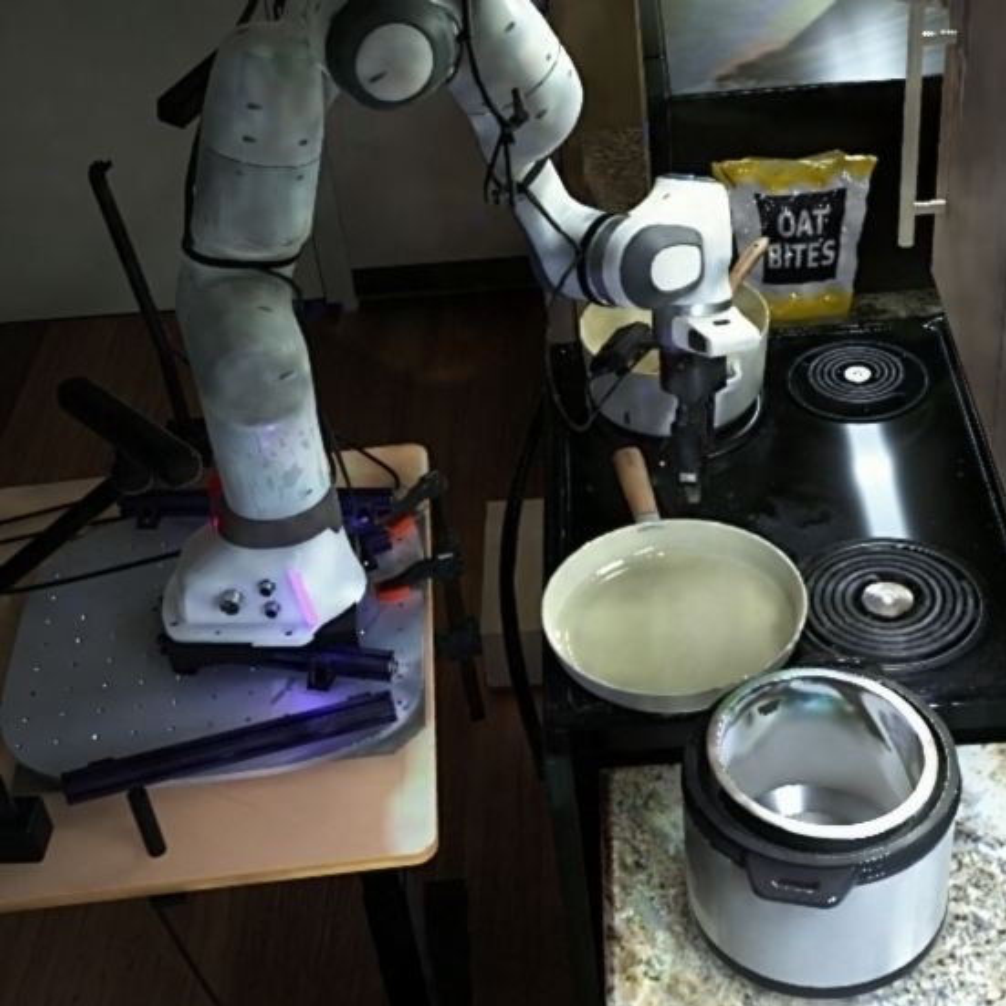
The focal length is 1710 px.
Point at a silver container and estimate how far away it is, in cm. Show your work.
Position in the image: (862, 754)
Edge pixels: (708, 761), (937, 761)
Apparent span = 937 - 708 = 229 px
Real span: about 20.5 cm
Distance from the camera = focal length * real span / apparent span = 1710 * 20.5 / 229 = 153.1 cm
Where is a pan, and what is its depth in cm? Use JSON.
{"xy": [687, 643], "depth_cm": 186.0}
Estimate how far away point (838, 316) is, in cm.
243.3
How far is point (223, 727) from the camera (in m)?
1.789
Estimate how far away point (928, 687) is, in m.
1.818
